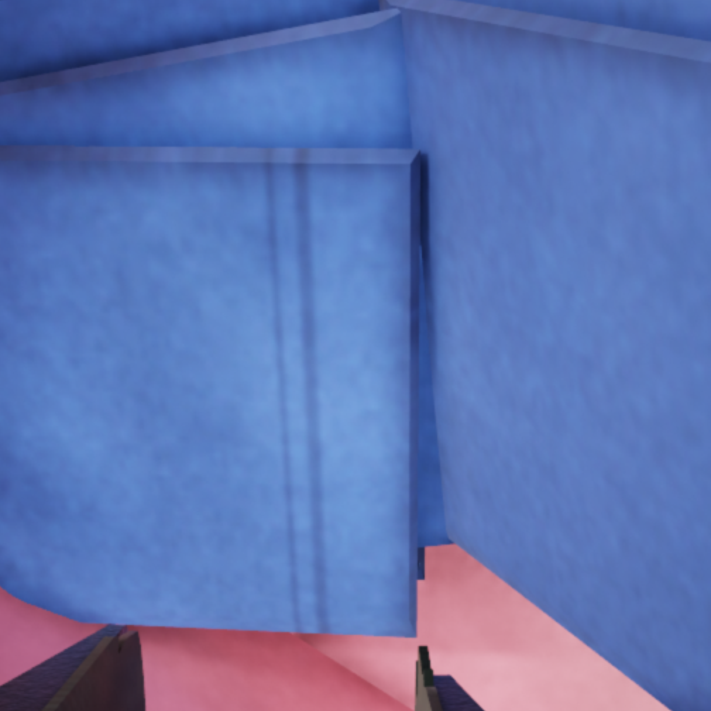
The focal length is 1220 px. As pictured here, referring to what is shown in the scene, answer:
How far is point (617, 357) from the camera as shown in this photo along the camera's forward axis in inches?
5.30

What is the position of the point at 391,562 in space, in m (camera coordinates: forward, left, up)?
(0.187, -0.005, -0.032)

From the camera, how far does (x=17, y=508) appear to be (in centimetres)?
18.8

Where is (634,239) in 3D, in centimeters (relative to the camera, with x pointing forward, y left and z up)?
(12.5, -2.9, 1.2)

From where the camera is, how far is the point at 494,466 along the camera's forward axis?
167mm

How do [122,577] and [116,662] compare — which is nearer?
[116,662]

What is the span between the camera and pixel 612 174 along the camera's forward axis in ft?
0.409

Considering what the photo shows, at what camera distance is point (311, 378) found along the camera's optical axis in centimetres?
17.0

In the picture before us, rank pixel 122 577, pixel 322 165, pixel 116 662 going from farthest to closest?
pixel 122 577, pixel 322 165, pixel 116 662

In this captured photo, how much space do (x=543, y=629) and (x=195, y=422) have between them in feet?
0.297

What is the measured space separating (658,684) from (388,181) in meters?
0.071

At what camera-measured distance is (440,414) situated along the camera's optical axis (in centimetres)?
17.5

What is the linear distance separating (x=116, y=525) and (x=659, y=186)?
0.105 meters

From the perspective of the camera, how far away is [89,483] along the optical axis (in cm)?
18.4

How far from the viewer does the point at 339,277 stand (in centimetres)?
16.1

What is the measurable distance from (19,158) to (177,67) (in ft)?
0.078

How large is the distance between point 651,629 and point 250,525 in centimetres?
6.5

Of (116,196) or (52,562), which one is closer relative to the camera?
(116,196)

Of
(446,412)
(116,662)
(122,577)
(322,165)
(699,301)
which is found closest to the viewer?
(116,662)

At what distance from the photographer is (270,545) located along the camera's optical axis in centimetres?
18.8

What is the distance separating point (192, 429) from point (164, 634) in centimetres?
5.3

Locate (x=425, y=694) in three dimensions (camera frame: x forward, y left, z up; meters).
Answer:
(0.097, -0.006, -0.027)

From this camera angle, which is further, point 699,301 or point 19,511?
point 19,511
